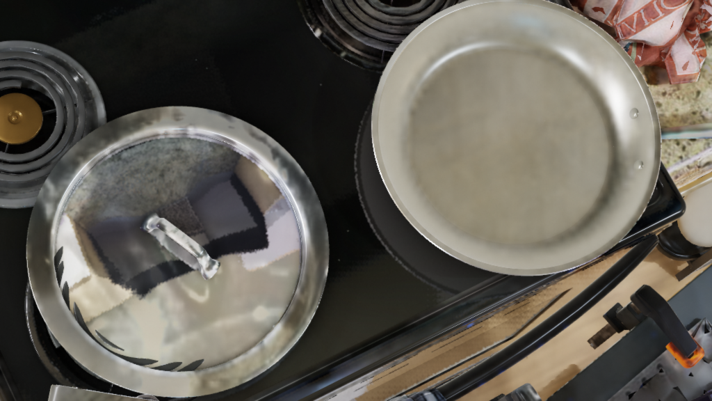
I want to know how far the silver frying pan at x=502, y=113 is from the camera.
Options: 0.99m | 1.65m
1.65m
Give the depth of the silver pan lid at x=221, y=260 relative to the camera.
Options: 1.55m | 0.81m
1.55m
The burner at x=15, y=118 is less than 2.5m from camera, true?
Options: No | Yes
Yes
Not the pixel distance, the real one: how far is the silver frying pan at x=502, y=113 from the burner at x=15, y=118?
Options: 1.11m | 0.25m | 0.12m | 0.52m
0.52m
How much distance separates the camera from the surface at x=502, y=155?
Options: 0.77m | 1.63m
1.63m
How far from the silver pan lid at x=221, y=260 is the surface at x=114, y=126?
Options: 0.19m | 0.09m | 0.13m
0.19m
